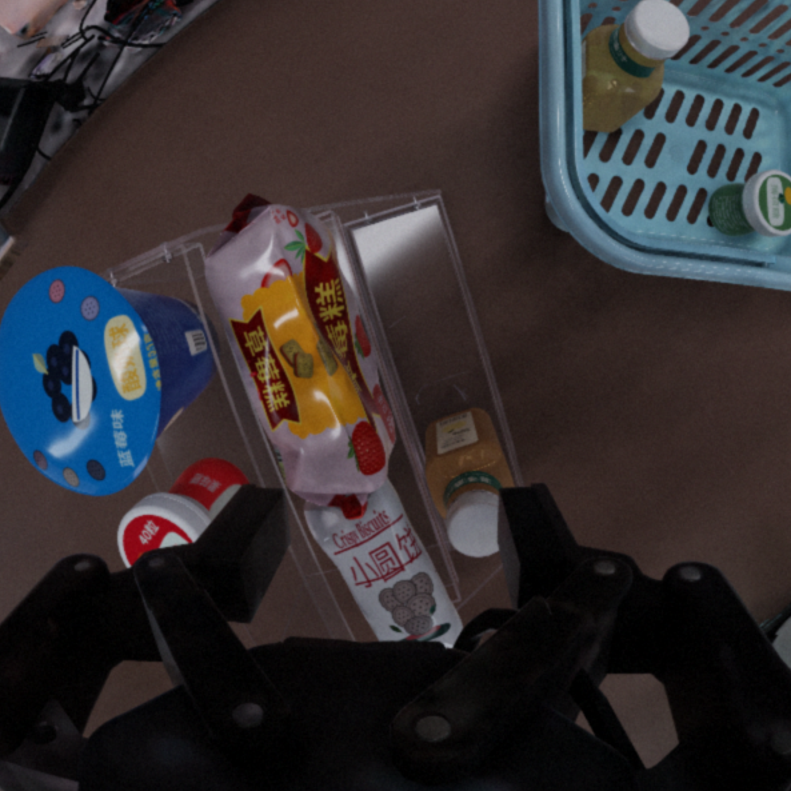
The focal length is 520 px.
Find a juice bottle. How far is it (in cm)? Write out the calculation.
Position in the image: (468, 462)
Endpoints: (425, 474), (500, 446)
Span in the image = sqrt((500 - 425)**2 + (474 - 446)**2) = 80 px
Physical span ~ 5.6 cm
Distance = focal length * physical span / span in the image = 520 * 5.6 / 80 = 36.4 cm
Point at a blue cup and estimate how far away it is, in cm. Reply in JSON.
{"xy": [112, 404], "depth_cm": 17.8}
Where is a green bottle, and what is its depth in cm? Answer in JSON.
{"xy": [768, 206], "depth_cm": 34.3}
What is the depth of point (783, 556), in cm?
49.9
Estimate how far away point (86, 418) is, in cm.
17.8
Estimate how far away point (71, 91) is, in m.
0.385
